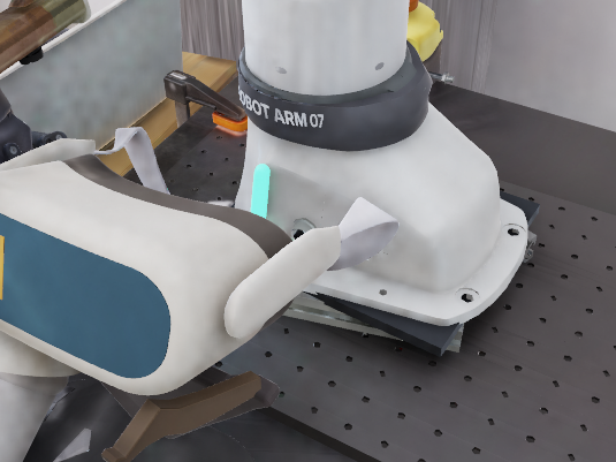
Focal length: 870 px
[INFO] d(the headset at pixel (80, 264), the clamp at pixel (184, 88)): 45.9cm
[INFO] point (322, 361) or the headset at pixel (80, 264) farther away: point (322, 361)
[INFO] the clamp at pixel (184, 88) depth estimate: 83.4cm
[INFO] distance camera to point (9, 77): 77.1cm
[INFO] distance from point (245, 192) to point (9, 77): 28.1cm
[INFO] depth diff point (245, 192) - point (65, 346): 23.3cm
